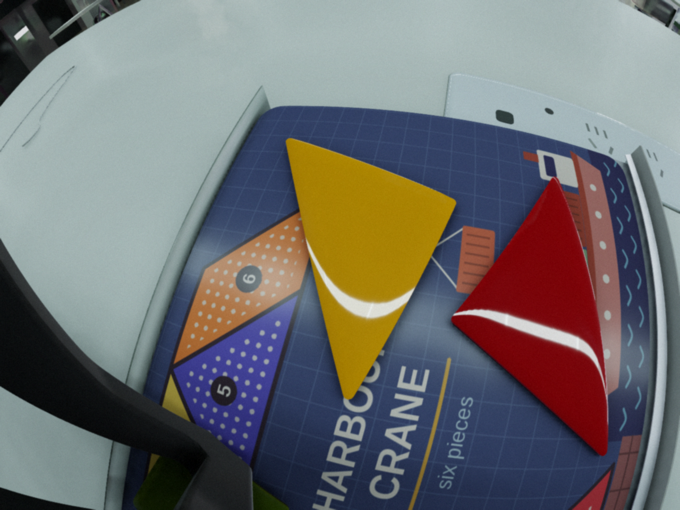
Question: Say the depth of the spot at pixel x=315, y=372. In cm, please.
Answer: 7.1

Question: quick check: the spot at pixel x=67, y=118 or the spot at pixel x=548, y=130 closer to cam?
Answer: spot at pixel x=548, y=130

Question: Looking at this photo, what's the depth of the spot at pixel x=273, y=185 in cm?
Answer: 9.5

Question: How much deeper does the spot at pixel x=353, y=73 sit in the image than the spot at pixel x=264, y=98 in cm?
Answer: 4.6

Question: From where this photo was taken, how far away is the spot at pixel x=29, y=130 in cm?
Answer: 25.8

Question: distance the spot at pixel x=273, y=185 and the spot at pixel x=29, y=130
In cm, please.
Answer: 47.9

